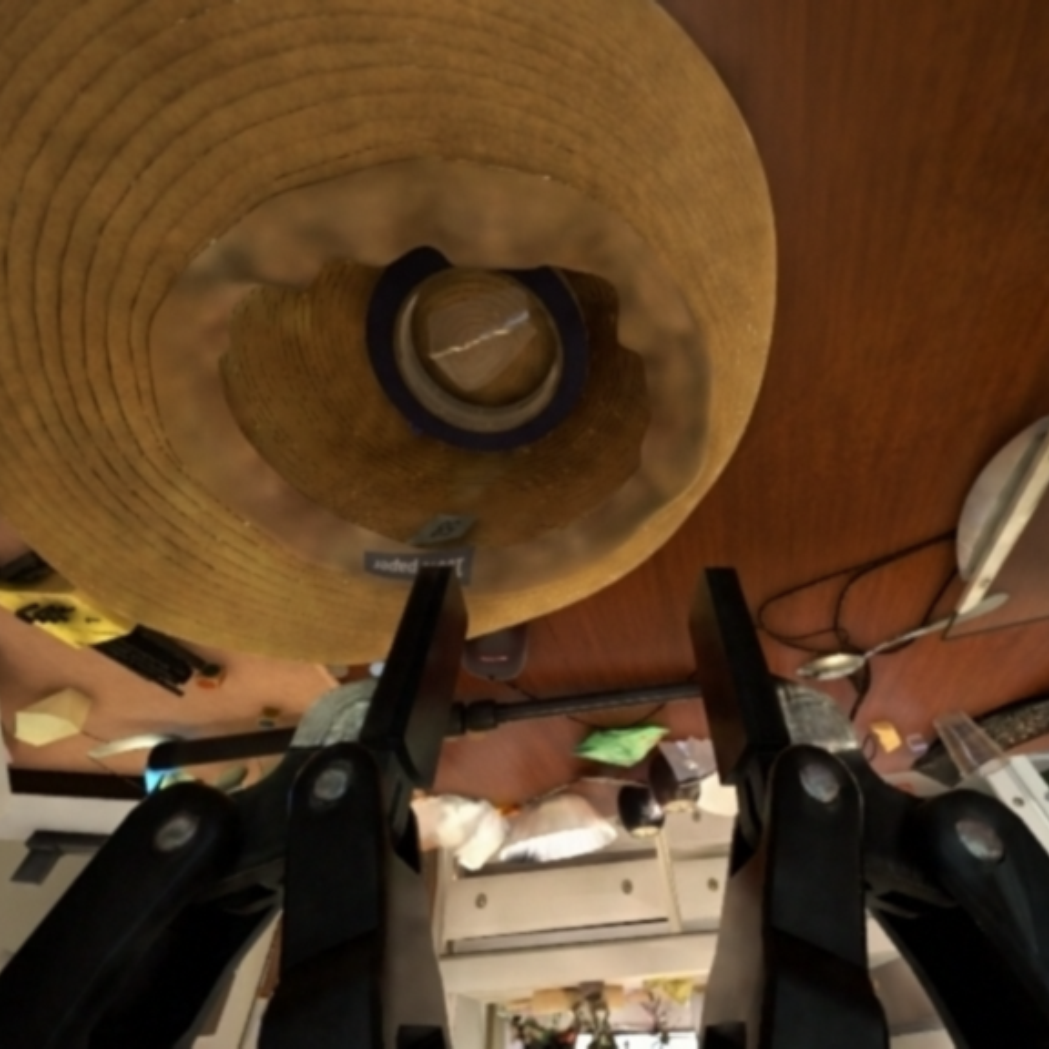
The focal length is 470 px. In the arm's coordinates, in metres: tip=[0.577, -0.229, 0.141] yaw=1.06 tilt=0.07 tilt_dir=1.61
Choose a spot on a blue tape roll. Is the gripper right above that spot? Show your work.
Blue tape roll: pixel (465, 432)
Where the gripper would land: (557, 340)
Offset right in the image ≈ -0.053 m
Offset up in the image ≈ -0.049 m
Image right, in the arm's axes = (cos(yaw), sin(yaw)) = (cos(1.06), sin(1.06)) = (0.489, 0.872)
Image up, in the arm's axes = (-sin(yaw), cos(yaw)) = (-0.872, 0.489)
Move = offset right × image right + offset up × image up = -0.053 × (0.489, 0.872) + (-0.049) × (-0.872, 0.489) = (0.017, -0.070) m
Goal = tip + move = (0.577, -0.229) + (0.017, -0.070) = (0.594, -0.299) m
Distance to move = √(0.017² + (-0.070)²) = 0.072 m
Lined up (within 0.02 m)? 0.072 ≥ 0.02, so no
